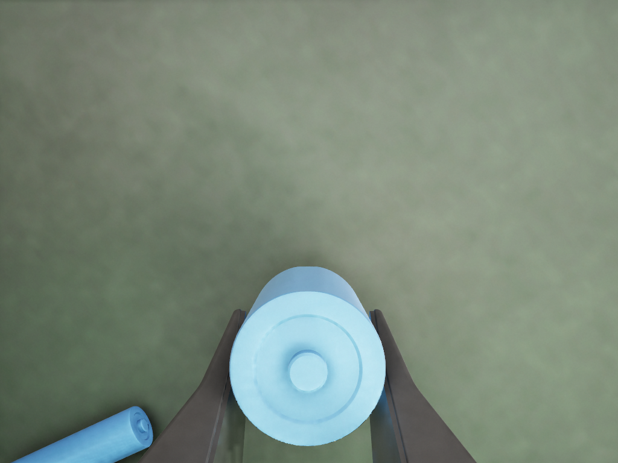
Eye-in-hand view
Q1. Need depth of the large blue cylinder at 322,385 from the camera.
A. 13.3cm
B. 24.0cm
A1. A

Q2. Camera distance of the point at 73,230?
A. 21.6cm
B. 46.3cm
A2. A

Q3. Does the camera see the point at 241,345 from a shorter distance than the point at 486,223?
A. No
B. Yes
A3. B

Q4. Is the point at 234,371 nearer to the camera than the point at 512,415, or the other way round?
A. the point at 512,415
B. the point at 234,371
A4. B

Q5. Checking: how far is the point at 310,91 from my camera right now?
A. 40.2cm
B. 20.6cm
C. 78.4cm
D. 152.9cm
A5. B

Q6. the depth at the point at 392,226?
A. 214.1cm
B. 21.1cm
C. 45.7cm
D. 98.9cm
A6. B

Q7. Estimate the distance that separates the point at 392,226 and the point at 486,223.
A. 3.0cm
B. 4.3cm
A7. A

